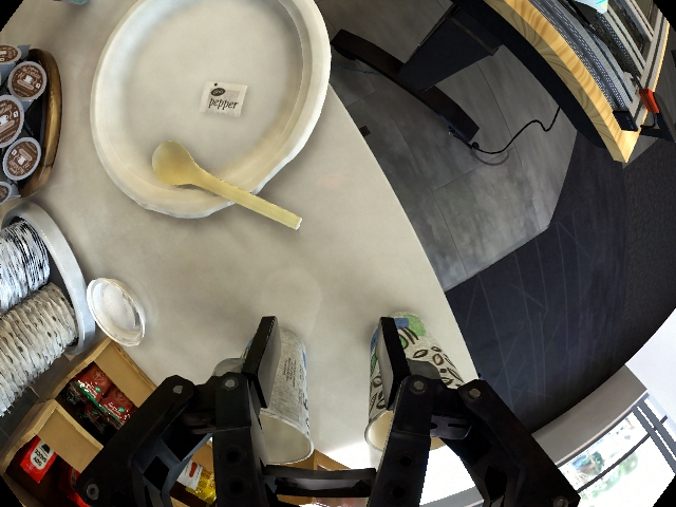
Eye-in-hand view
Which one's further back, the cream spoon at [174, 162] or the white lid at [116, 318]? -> The white lid.
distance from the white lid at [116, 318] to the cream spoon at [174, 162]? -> 0.222 m.
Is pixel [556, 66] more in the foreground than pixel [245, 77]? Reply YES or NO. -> NO.
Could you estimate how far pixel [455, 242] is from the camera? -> 1.152 m.
